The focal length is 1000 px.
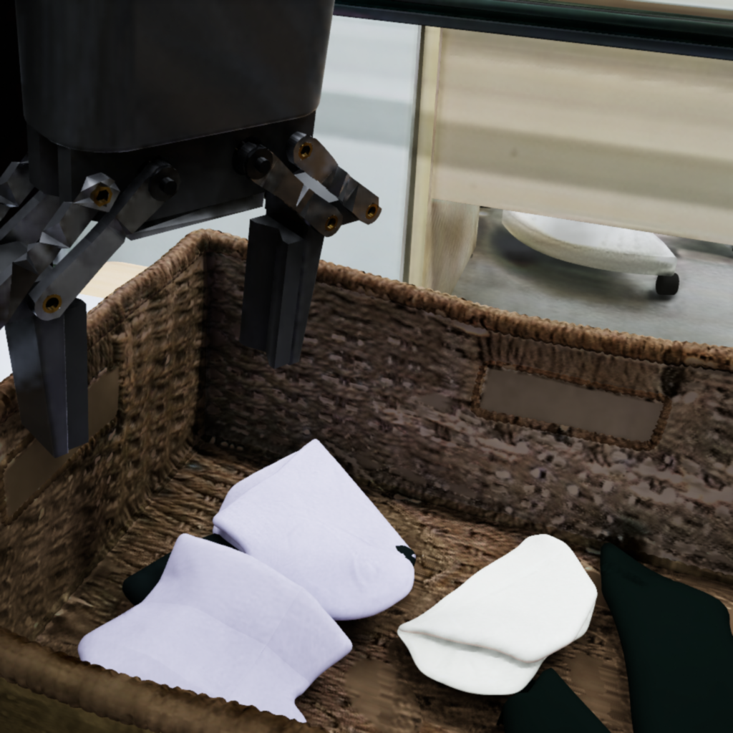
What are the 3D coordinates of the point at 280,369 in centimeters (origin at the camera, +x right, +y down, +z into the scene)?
(-4.3, 0.2, 50.1)

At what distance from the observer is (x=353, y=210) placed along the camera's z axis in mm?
354

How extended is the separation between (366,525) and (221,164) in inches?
7.85

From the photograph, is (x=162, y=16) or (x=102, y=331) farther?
(x=102, y=331)

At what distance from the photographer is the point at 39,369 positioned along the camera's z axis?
30.0cm

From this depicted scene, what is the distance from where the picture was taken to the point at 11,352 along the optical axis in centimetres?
31.2

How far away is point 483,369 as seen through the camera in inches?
18.15

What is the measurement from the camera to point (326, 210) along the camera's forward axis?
344 millimetres

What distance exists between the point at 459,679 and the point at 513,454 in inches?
4.91

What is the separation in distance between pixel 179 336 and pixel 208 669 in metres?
0.168

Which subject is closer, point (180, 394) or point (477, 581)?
point (477, 581)

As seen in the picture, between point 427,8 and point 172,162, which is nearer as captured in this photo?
point 172,162

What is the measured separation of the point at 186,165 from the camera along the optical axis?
0.973 feet

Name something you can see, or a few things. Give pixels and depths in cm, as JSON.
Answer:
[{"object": "cream sock", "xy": [485, 654], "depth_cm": 38.8}, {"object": "purple sock", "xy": [335, 518], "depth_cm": 44.0}]

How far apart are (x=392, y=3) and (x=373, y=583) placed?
1016 mm

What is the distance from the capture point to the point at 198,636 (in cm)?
37.6

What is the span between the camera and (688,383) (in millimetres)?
431

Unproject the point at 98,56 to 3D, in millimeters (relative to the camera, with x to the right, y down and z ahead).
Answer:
(-68, -78, 251)
